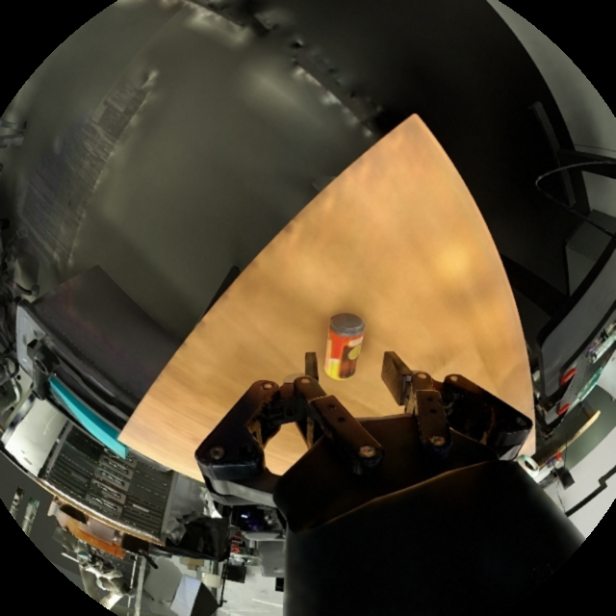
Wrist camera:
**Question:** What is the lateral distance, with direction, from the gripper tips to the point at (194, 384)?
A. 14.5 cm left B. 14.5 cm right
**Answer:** A.

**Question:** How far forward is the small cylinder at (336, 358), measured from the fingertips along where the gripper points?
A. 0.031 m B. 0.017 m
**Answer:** B.

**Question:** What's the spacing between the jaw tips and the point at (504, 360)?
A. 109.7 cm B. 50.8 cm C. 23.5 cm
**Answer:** C.

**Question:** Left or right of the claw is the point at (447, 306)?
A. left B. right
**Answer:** B.

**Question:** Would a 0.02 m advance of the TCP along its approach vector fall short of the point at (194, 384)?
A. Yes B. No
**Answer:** A.

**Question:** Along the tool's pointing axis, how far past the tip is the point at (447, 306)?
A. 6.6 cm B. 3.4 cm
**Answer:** B.

